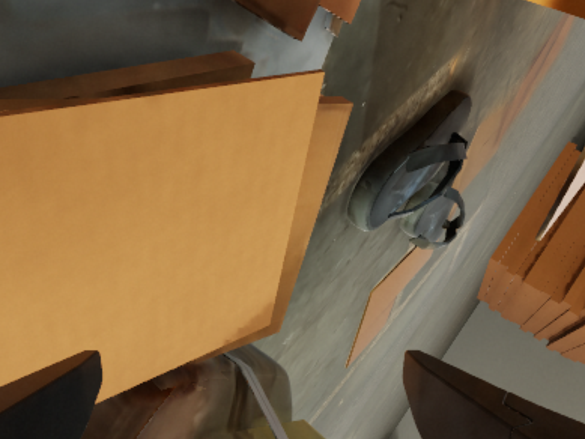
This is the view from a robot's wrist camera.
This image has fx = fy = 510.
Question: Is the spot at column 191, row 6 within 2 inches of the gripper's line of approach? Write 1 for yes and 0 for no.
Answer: 0

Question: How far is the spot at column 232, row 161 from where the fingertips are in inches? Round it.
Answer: 3

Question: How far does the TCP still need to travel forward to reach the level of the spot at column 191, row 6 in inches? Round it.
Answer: 5

